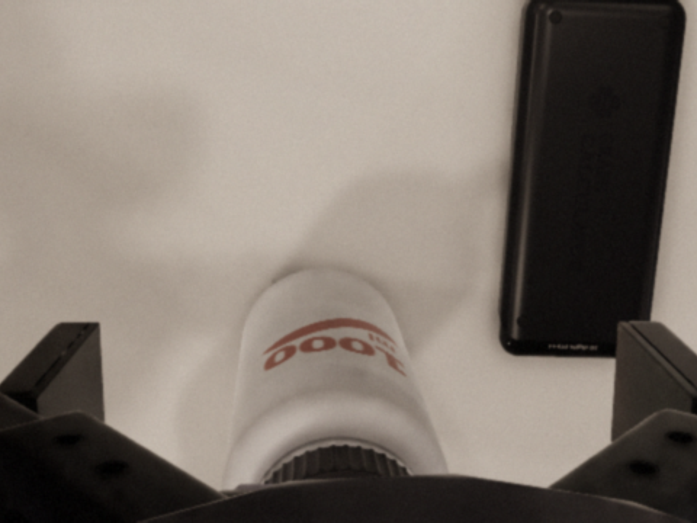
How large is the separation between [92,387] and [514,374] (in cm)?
45.8

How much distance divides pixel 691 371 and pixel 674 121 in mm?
454

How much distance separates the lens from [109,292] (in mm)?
568

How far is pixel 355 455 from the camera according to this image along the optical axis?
1.169ft

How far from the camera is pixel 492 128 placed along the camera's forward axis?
1.834 feet

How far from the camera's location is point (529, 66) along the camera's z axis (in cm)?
53.3

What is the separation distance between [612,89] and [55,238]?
312mm

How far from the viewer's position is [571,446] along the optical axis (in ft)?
1.993

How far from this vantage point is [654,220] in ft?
1.822

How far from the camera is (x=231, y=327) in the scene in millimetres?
577

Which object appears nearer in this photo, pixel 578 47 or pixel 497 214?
pixel 578 47

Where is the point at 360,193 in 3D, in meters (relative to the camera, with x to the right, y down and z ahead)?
(0.007, -0.038, 0.563)

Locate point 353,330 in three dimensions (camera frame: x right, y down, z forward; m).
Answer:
(0.002, 0.031, 0.462)

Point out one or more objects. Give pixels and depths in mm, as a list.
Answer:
- black rectangular slab (583, 281): 561 mm
- white water bottle (366, 397): 383 mm
- black calculator (596, 353): 578 mm

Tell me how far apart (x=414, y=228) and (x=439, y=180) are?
0.030 metres

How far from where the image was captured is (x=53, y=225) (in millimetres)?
557

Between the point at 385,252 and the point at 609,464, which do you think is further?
the point at 385,252
